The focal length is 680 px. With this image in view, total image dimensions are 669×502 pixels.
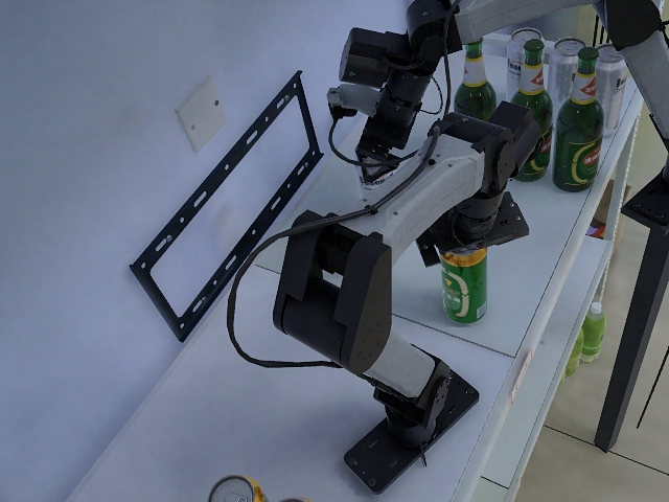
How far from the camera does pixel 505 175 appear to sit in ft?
2.368

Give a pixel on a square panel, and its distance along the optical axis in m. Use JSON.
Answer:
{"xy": [207, 117], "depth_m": 1.022}

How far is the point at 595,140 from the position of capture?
1082mm

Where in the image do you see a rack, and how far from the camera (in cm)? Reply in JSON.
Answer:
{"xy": [486, 439], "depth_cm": 91.2}

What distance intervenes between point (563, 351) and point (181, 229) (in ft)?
3.021

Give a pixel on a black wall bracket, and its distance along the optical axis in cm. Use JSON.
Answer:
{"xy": [306, 162], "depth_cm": 132.2}

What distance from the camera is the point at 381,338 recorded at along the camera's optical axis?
0.611 m

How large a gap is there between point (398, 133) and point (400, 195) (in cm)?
40.5

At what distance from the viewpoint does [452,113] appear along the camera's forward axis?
721 mm

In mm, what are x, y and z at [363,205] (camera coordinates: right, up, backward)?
(26, 41, -606)

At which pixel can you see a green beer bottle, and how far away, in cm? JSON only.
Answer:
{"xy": [573, 133], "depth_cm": 107.3}

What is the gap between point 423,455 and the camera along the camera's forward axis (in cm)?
89.0

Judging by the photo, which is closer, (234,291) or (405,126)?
(234,291)

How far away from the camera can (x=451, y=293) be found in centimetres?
98.1

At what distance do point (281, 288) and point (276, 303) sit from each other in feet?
0.056

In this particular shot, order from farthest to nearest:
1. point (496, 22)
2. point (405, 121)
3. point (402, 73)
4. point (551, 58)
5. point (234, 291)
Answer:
point (551, 58) → point (405, 121) → point (402, 73) → point (496, 22) → point (234, 291)

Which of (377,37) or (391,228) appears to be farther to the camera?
(377,37)

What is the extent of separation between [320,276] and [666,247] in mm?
827

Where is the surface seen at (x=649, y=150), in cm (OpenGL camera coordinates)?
(107.4, 34.4, -230.2)

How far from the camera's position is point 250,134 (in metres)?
1.138

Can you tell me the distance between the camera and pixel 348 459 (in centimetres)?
89.8
